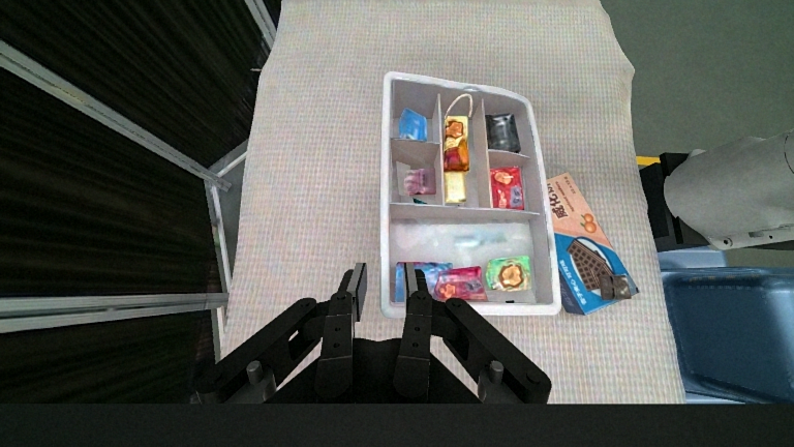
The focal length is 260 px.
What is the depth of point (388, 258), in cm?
19.8
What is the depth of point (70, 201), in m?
0.602
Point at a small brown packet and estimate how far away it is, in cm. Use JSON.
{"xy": [633, 292], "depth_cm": 38.7}
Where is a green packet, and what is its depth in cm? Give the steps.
Pixel: (509, 273)
Opposite edges: (487, 279), (531, 279)
Size in pixels = 531 - 487 = 44 px
True size ≈ 4.0 cm
Distance from the camera = focal length · true size / size in pixels = 260 · 4.0 / 44 = 23.6 cm
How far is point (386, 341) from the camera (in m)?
0.117
